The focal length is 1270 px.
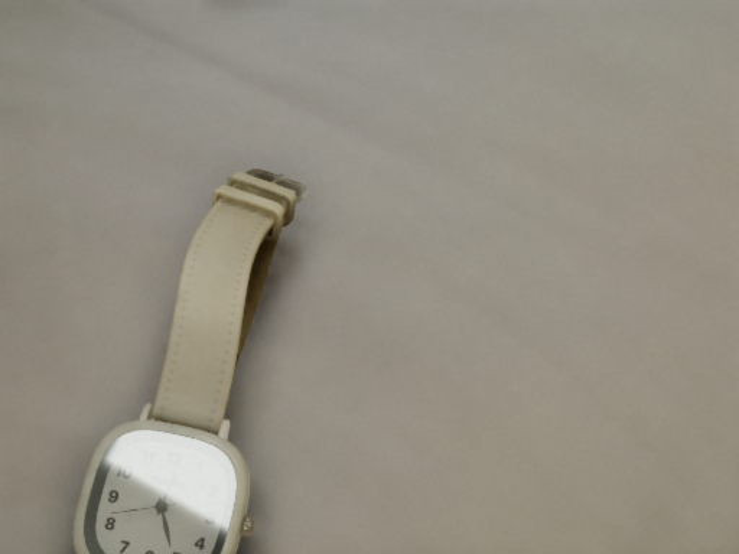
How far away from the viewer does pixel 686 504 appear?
28.5 centimetres

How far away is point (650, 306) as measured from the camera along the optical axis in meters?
0.316

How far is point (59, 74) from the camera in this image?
0.339 meters

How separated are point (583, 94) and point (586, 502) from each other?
12.5cm

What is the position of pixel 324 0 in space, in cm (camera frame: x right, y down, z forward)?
(-1.3, -8.0, 36.6)

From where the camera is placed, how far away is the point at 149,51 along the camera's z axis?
34.7 centimetres

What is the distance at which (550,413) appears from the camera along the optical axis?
0.968 ft

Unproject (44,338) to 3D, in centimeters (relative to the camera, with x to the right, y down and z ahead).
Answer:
(-7.5, 1.4, 29.2)

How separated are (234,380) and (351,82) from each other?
100 mm

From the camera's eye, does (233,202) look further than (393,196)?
No

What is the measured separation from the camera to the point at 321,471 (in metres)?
0.280

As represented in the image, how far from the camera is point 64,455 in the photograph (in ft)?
0.906

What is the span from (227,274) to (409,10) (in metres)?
0.131

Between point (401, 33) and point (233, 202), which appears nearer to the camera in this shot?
point (233, 202)

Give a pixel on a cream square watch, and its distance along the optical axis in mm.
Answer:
[192,465], 254 mm

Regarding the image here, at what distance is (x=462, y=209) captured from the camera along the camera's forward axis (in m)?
0.327

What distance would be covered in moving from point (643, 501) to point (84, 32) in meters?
0.194
